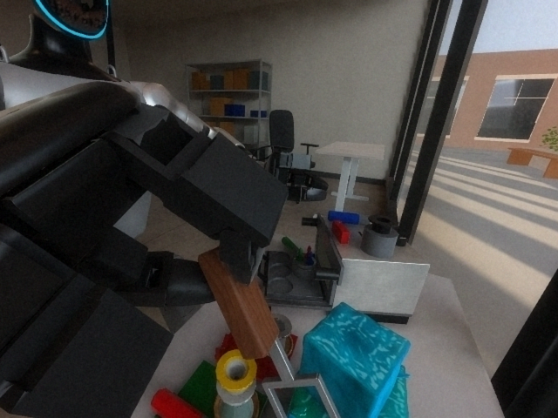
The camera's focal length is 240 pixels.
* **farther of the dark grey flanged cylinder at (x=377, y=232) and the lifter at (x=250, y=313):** dark grey flanged cylinder
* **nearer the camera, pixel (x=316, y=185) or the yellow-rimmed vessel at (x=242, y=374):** yellow-rimmed vessel at (x=242, y=374)
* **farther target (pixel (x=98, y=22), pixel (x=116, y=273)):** pixel (x=98, y=22)
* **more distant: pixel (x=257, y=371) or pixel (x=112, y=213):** pixel (x=257, y=371)
